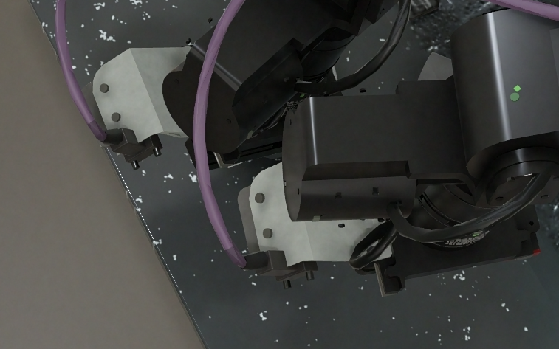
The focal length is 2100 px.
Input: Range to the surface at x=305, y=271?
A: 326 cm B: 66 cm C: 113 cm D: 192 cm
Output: C
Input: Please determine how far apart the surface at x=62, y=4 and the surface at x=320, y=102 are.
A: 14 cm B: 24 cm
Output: B
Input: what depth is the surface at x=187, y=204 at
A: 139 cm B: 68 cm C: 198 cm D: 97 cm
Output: A
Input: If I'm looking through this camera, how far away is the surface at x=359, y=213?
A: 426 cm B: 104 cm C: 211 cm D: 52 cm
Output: B
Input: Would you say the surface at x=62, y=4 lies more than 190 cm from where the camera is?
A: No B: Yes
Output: A
